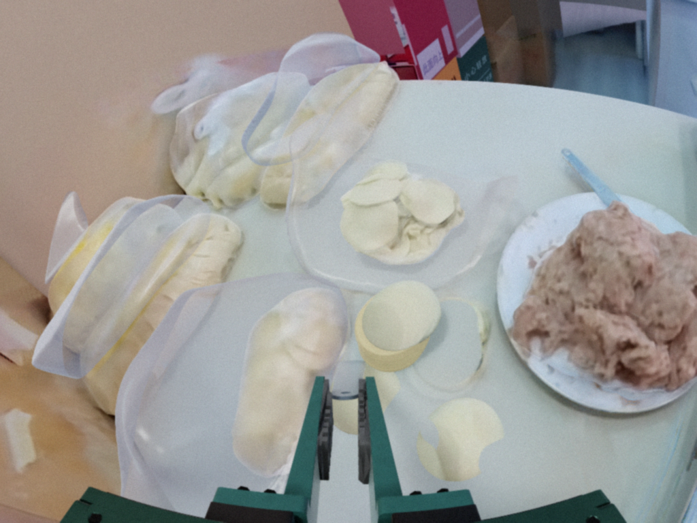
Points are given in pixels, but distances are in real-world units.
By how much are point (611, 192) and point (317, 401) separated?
35.6 centimetres

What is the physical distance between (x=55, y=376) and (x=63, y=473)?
19.0cm

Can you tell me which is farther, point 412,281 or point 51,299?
point 51,299

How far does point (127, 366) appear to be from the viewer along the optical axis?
37.0 centimetres

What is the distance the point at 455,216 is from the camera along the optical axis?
0.350 m

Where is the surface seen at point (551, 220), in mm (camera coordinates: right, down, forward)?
(207, -42, 311)

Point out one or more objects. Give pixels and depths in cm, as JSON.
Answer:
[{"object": "pink meat filling", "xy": [606, 306], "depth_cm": 20.8}]

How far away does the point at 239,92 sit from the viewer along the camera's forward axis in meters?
0.611

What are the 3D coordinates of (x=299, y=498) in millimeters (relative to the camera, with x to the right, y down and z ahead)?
(-14, 65, 80)

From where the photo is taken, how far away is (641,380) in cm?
17.7

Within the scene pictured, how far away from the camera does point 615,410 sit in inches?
7.27

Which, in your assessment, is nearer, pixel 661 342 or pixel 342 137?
pixel 661 342

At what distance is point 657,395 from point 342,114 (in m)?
0.547

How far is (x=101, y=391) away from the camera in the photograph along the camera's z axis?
0.357m

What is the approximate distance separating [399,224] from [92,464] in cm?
41.1

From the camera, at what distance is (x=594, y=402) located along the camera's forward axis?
0.645ft

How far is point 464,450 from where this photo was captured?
0.764 feet

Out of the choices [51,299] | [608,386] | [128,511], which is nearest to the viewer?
[128,511]
